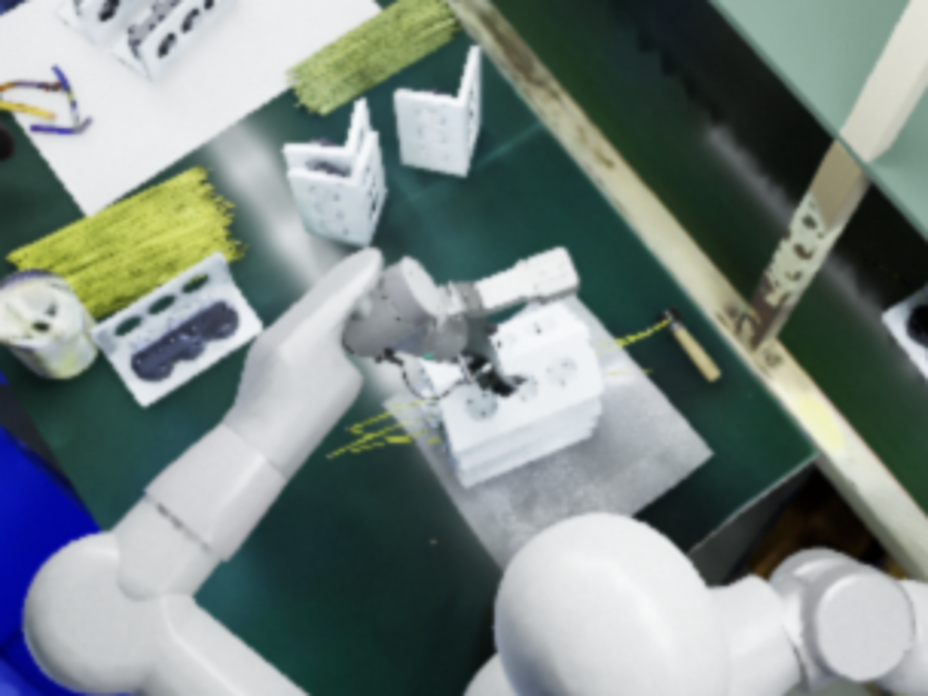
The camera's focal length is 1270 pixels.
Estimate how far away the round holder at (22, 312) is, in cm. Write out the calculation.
True size ≈ 14.7 cm
Edges: (3, 280), (88, 366)
Size in the image = sqrt((88 - 3)^2 + (366 - 280)^2) = 121 px
Distance = focal length * true size / size in the image = 1270 * 14.7 / 121 = 154.3 cm
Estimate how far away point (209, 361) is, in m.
1.607
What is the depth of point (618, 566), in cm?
81.6
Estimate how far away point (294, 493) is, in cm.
155.9
